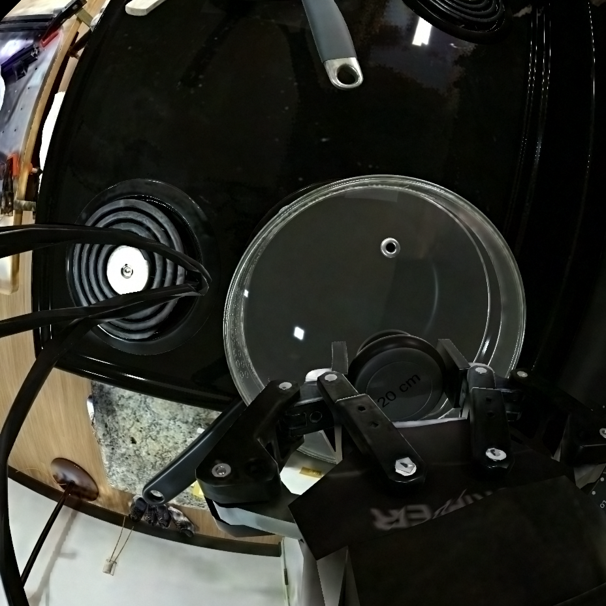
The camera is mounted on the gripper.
Prompt: Could you tell me how far to the left or right the grey pan at [325, 39] is from the fingers?
Response: 3.8 cm to the left

Prompt: How much further along its pointing direction must the tool tip go to reach the level of the grey pan at [325, 39]?
Response: 7.6 cm

